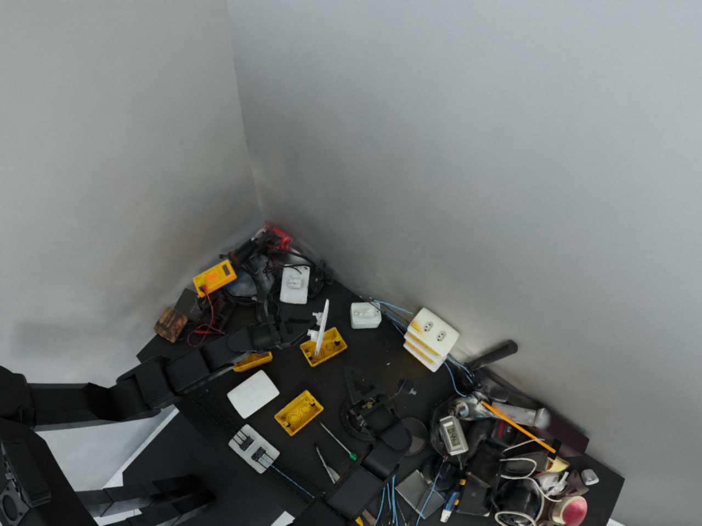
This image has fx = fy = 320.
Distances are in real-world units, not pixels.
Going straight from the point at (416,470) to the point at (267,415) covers 42 cm.
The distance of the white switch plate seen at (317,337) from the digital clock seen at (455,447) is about 46 cm.
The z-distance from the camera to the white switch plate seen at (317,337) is 66 cm.
